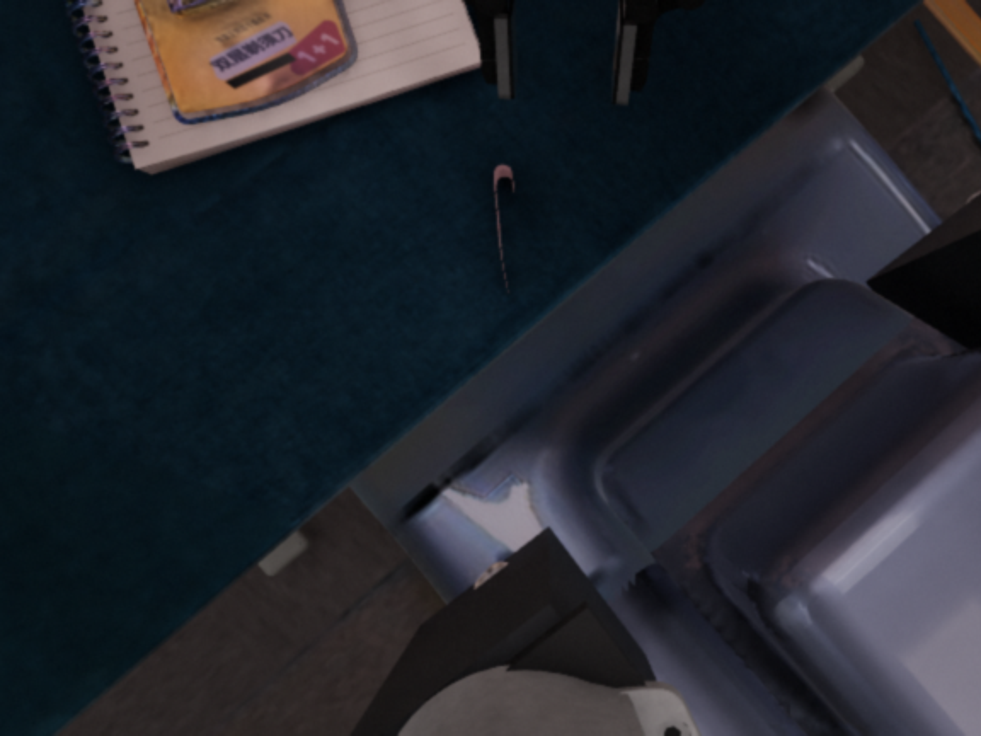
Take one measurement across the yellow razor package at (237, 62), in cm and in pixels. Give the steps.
Real size: about 9.6 cm
Endpoints: (155, 62), (353, 62)
Size in the image = 353 - 155 = 198 px
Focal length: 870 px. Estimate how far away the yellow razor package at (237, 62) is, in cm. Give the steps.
Distance = focal length * real size / size in the image = 870 * 9.6 / 198 = 42.2 cm
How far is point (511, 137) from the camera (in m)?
0.44
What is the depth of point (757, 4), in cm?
45.2
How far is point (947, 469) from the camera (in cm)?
41.1
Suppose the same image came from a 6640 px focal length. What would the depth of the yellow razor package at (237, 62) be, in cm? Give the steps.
Distance = focal length * real size / size in the image = 6640 * 9.6 / 198 = 321.9 cm
